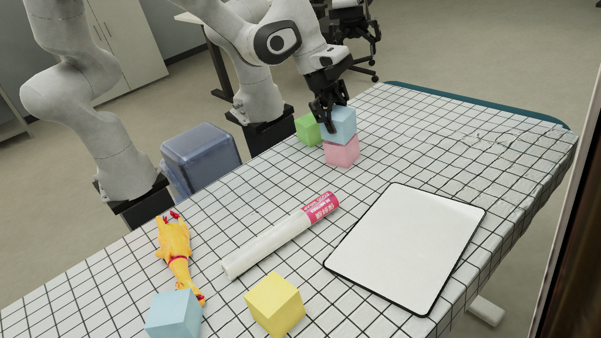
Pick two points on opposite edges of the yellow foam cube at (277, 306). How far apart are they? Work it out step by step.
Physical span ≈ 9.9 cm
Endpoints: (256, 285), (295, 324)
Span in pixels = √((295 - 256)² + (324 - 285)²) = 55 px
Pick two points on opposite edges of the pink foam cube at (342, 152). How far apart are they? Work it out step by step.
Physical span ≈ 9.8 cm
Endpoints: (325, 156), (359, 149)
Span in pixels = √((359 - 325)² + (156 - 149)²) = 35 px
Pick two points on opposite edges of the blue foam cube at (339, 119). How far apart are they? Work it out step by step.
Physical span ≈ 9.8 cm
Endpoints: (334, 142), (343, 106)
Span in pixels = √((343 - 334)² + (142 - 106)²) = 37 px
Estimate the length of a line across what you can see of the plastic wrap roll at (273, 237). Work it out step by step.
Physical span ≈ 30.0 cm
Endpoints: (224, 271), (336, 196)
Span in pixels = √((336 - 224)² + (271 - 196)²) = 135 px
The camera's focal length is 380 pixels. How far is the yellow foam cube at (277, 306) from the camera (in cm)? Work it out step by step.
Distance = focal length × physical span / span in pixels = 380 × 9.9 / 55 = 68.4 cm
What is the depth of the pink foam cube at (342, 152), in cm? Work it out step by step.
Distance = focal length × physical span / span in pixels = 380 × 9.8 / 35 = 106.4 cm
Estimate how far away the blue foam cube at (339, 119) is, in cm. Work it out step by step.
Distance = focal length × physical span / span in pixels = 380 × 9.8 / 37 = 100.6 cm
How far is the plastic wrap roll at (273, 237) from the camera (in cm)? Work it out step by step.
Distance = focal length × physical span / span in pixels = 380 × 30.0 / 135 = 84.4 cm
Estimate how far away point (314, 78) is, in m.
0.920
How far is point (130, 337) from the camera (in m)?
0.736
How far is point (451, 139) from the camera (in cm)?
104.2
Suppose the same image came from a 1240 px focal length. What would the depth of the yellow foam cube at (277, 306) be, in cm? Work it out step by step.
Distance = focal length × physical span / span in pixels = 1240 × 9.9 / 55 = 223.2 cm
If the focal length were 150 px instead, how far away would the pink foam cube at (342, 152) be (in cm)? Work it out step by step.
Distance = focal length × physical span / span in pixels = 150 × 9.8 / 35 = 42.0 cm
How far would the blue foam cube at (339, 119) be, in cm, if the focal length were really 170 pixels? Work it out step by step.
Distance = focal length × physical span / span in pixels = 170 × 9.8 / 37 = 45.0 cm
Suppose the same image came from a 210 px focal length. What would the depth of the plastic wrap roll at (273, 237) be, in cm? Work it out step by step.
Distance = focal length × physical span / span in pixels = 210 × 30.0 / 135 = 46.7 cm
